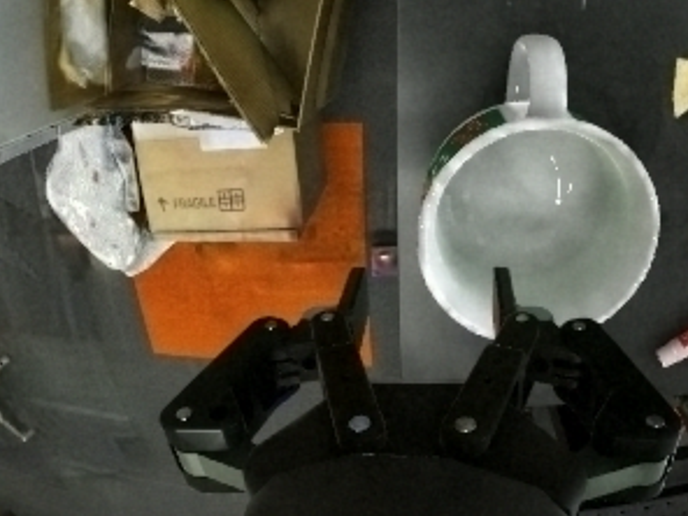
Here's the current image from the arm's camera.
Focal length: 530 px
Along the camera's viewing axis, the point at (294,175) is 34 inches out.
Of the point at (621,26) and the white green mug near (575,205), the one sitting further away is the white green mug near (575,205).
The point at (233,156) lies at roughly 34 inches from the camera.
Seen from the camera, the point at (277,370) lies at a depth of 7 inches.
